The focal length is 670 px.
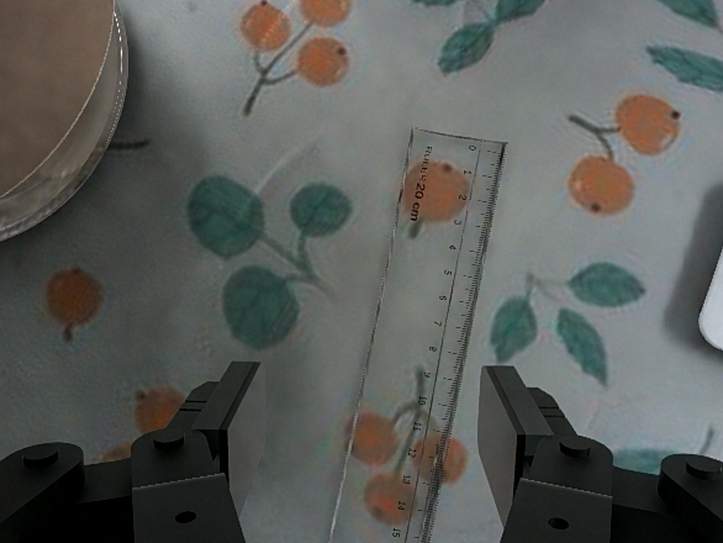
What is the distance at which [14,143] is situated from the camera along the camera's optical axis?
19.2cm

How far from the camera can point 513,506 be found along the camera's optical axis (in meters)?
0.086

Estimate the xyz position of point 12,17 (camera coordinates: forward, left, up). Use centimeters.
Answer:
(17.9, 9.2, 6.7)

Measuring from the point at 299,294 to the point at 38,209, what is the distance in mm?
107

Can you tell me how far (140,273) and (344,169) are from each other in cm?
9.4

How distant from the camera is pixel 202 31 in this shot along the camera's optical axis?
283 millimetres

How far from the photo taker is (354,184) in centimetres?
26.8

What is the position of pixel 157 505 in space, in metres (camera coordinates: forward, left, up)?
(0.085, 0.026, -0.029)

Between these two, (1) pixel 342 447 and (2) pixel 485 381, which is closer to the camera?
(2) pixel 485 381

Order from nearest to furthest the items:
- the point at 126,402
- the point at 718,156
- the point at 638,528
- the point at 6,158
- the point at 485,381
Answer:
1. the point at 638,528
2. the point at 485,381
3. the point at 6,158
4. the point at 718,156
5. the point at 126,402

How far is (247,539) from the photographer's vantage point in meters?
0.261

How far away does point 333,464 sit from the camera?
10.22 inches

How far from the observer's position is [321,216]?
0.269 meters

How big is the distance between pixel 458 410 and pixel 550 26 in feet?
0.506

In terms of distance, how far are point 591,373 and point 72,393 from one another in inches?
8.06

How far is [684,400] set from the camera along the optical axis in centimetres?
24.5

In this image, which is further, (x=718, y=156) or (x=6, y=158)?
(x=718, y=156)
